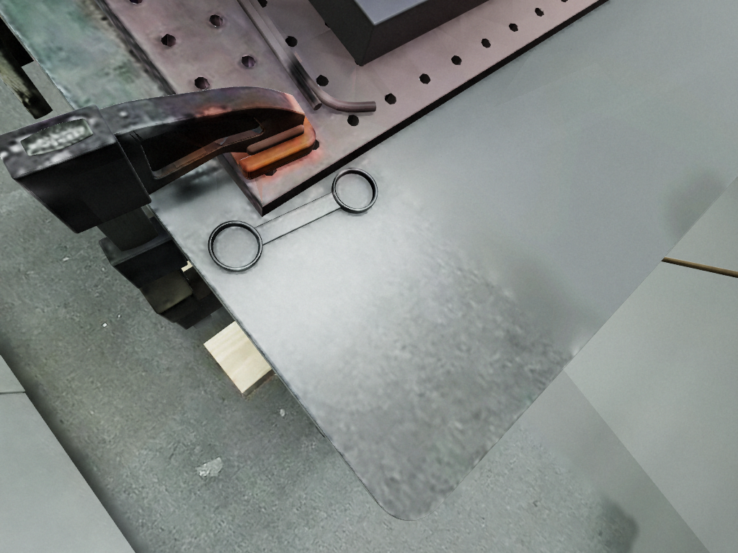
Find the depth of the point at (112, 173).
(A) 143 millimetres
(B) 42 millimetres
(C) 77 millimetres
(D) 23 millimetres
A

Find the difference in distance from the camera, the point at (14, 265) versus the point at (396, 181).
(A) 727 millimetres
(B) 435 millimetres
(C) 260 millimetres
A

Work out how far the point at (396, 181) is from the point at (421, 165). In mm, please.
19 millimetres

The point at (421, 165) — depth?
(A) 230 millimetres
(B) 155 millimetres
A

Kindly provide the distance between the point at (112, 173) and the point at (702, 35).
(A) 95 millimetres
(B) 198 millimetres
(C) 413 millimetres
C

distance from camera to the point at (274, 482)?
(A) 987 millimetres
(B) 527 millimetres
A

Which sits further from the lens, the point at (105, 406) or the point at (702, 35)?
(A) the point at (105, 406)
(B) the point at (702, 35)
A

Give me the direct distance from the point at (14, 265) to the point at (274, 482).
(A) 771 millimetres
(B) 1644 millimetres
A

